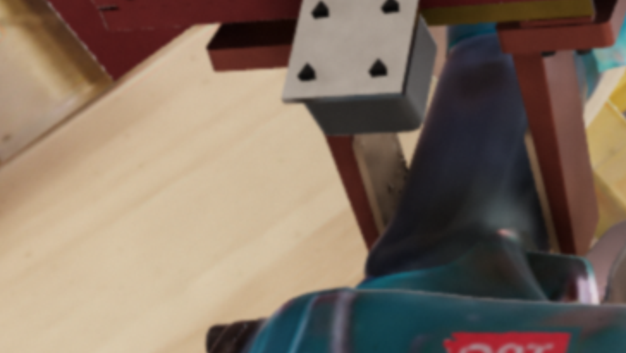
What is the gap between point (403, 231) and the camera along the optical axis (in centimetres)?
47.4

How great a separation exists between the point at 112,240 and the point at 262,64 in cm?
23.8

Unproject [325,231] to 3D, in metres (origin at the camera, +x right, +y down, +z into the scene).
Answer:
(0.004, 0.019, 0.689)

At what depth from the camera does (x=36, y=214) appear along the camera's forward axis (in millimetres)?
700

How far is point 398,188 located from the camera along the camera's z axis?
50.4 cm

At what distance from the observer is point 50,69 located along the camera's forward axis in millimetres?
778

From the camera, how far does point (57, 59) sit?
2.558 ft

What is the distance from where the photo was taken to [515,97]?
500 mm

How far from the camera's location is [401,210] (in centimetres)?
48.1

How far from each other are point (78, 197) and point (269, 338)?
272 mm

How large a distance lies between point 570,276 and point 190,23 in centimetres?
10.3

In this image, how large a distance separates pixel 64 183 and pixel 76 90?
0.256 ft

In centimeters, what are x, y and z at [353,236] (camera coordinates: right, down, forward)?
(1.4, 2.0, 68.7)

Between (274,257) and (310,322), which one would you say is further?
(274,257)

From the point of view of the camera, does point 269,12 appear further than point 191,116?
No

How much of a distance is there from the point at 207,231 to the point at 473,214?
0.23m

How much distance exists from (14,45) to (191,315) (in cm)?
15.9

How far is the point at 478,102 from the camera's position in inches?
19.77

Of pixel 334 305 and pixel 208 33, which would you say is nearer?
pixel 334 305

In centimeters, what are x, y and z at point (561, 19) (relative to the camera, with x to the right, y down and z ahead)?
(5.3, -3.4, 43.6)

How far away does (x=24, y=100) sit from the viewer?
0.77m
